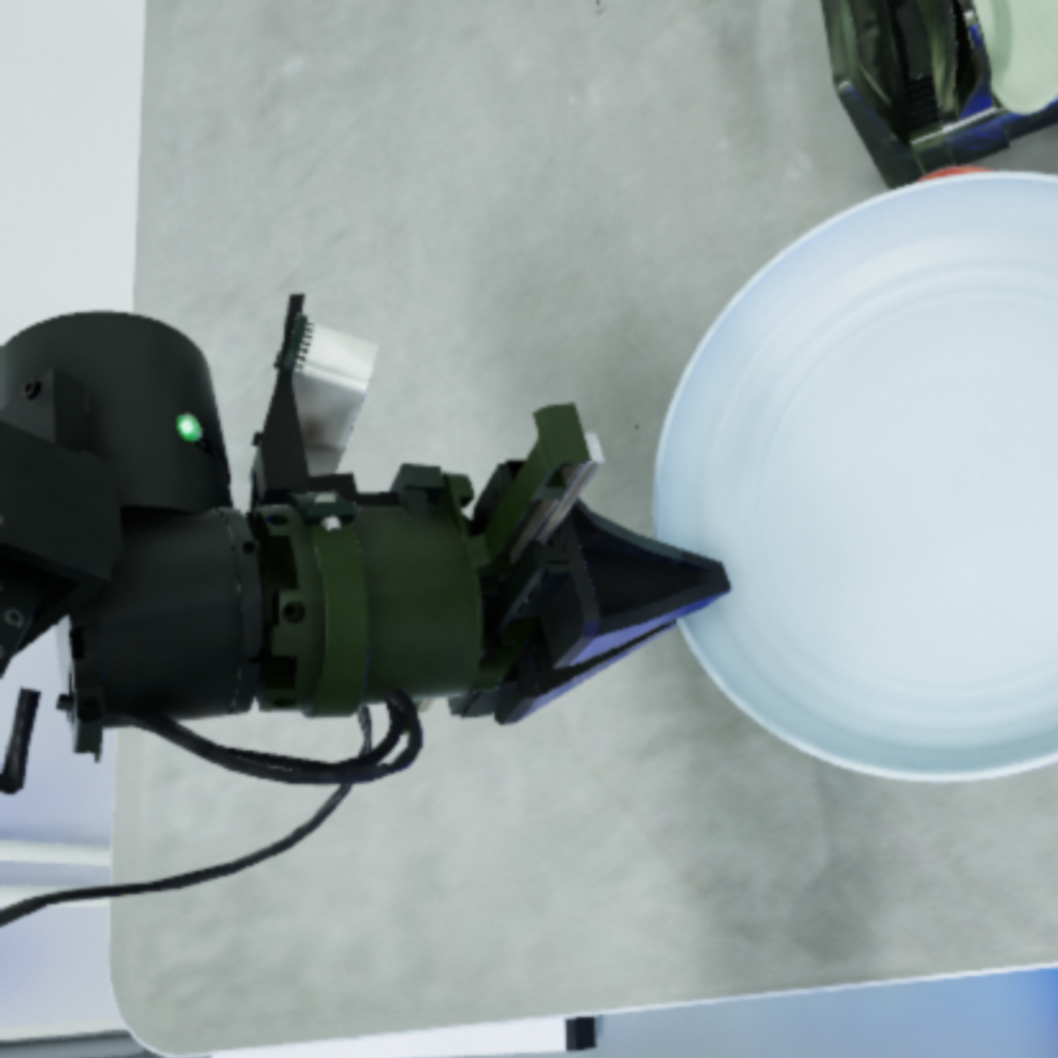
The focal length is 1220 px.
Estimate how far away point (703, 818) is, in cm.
50.2
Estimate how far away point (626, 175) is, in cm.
59.9
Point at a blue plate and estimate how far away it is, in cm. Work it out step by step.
Pixel: (920, 531)
Edge pixels: (896, 189), (1052, 763)
Apparent size = √((1052 − 896)² + (763 − 189)²) = 595 px
True size ≈ 19.4 cm
Depth = focal length × true size / apparent size = 1220 × 19.4 / 595 = 39.8 cm
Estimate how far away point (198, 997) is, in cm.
60.1
